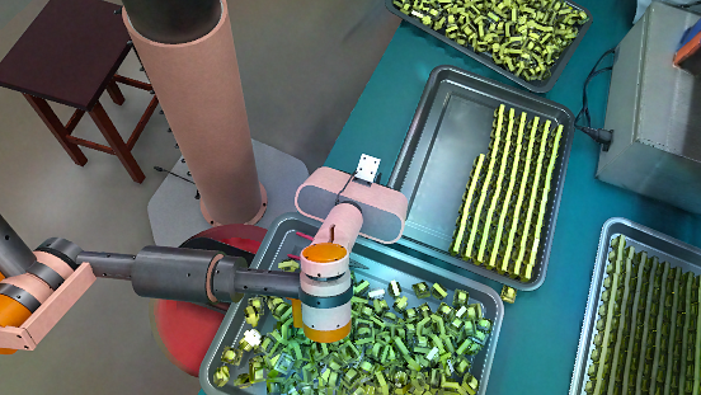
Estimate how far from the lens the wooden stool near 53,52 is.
123.7 centimetres
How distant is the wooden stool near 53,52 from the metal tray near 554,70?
119.5 centimetres
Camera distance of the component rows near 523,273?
76.8 centimetres
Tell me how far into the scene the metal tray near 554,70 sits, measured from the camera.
96.9 centimetres
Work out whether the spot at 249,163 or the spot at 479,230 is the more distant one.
the spot at 249,163
